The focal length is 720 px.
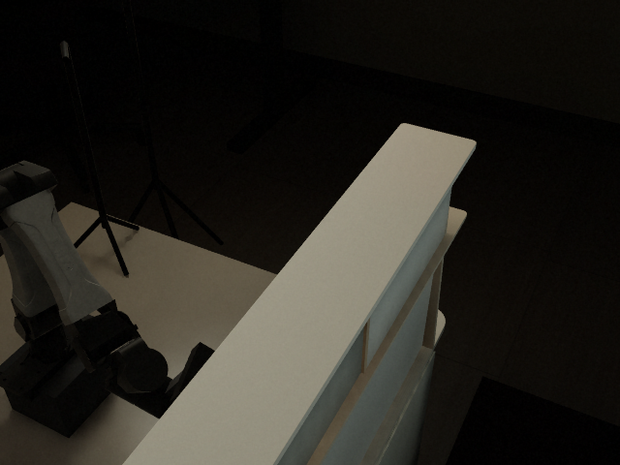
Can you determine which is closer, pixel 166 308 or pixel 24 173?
pixel 24 173

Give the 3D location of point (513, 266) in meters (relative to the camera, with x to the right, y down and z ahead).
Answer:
(0.660, 0.111, 2.334)

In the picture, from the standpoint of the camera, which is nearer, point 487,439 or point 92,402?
point 92,402

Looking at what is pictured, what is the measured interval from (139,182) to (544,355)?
1.556m

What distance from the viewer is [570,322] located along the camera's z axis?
84.34 inches

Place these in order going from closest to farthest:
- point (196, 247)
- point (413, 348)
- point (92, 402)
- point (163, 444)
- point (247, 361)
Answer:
point (163, 444)
point (247, 361)
point (413, 348)
point (92, 402)
point (196, 247)

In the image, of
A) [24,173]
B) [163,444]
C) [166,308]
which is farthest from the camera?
[166,308]

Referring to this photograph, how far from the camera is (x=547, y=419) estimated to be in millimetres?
1863

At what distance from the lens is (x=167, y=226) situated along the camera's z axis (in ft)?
8.203

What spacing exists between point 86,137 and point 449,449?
1.142 m

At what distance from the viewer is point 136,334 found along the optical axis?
1.028 meters

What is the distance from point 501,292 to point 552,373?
333mm

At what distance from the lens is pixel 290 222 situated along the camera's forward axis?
2.517 m

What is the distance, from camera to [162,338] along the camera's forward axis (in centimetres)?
151.1

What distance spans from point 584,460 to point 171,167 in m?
1.775

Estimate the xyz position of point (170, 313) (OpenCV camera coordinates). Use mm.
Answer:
(-302, 176, 1569)

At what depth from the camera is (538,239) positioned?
8.009ft

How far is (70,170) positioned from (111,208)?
32.6cm

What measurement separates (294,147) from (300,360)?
2168 mm

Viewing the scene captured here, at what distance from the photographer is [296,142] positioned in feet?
9.586

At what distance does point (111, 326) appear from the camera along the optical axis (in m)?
1.006

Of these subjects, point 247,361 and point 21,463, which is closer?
point 247,361

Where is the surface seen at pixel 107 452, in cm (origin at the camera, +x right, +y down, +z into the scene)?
(-36.3, 39.4, 128.9)
